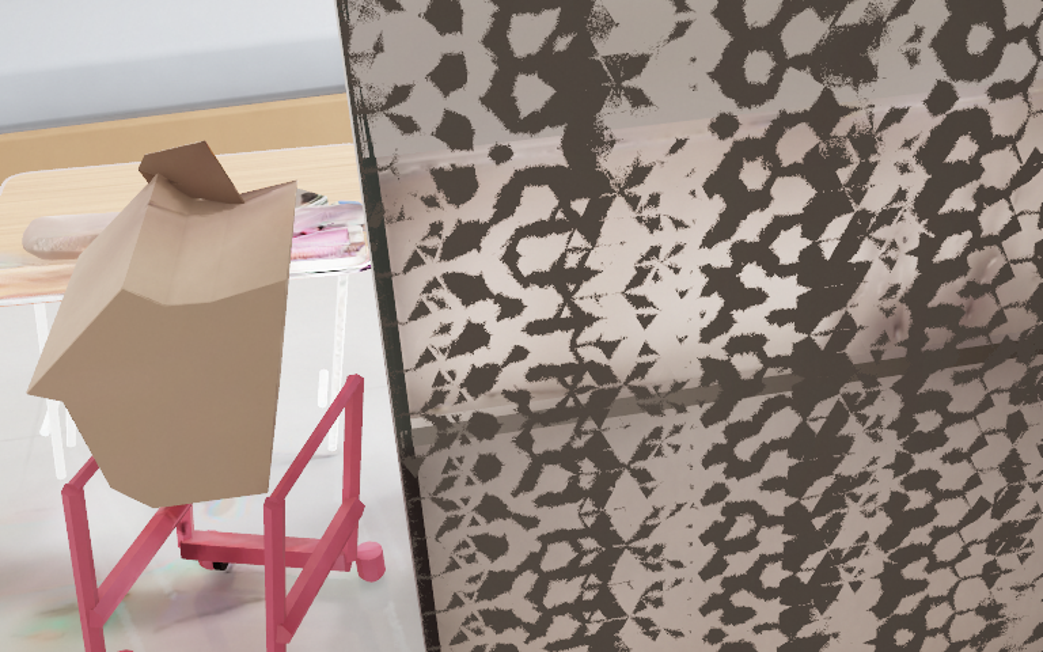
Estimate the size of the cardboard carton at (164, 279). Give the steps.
Physical size: about 51.1 cm
Edge pixels: (140, 502), (179, 146)
Size in pixels = sqrt((179 - 140)^2 + (502 - 146)^2) = 358 px
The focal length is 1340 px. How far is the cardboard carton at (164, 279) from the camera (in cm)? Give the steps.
Depth = focal length * physical size / size in pixels = 1340 * 51.1 / 358 = 191.3 cm
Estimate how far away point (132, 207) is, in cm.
198.7
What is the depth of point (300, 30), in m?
3.409
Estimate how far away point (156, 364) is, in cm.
176.9
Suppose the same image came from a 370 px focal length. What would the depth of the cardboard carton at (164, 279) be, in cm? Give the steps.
Depth = focal length * physical size / size in pixels = 370 * 51.1 / 358 = 52.8 cm
